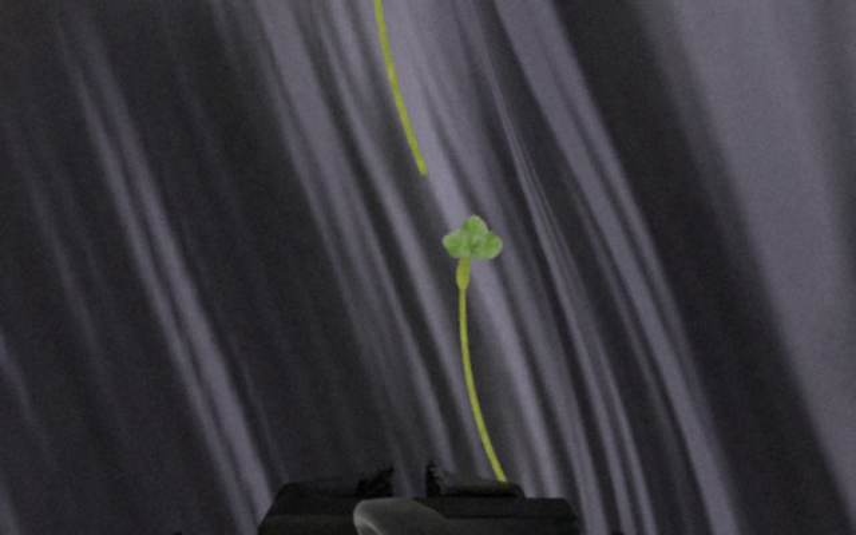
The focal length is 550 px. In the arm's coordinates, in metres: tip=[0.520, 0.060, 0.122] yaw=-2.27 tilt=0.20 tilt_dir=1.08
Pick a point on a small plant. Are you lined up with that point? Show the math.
Small plant: at (474, 229)
Spot straight below the gripper: (454, 388)
Gap right in the picture ≈ 0.013 m
Gap up in the picture ≈ 0.092 m
Picture right, in the arm's axes = (cos(yaw), sin(yaw)) = (cos(-2.27), sin(-2.27)) = (-0.644, -0.765)
Picture up, in the arm's axes = (-sin(yaw), cos(yaw)) = (0.765, -0.644)
Move = gap right × picture right + gap up × picture up = 0.013 × (-0.644, -0.765) + 0.092 × (0.765, -0.644) = (0.062, -0.069) m
Target = tip + move = (0.520, 0.060) + (0.062, -0.069) = (0.582, -0.009) m
Length of the move = √(0.062² + (-0.069)²) = 0.093 m
Lined up (within 0.02 m)? 0.093 ≥ 0.02, so no
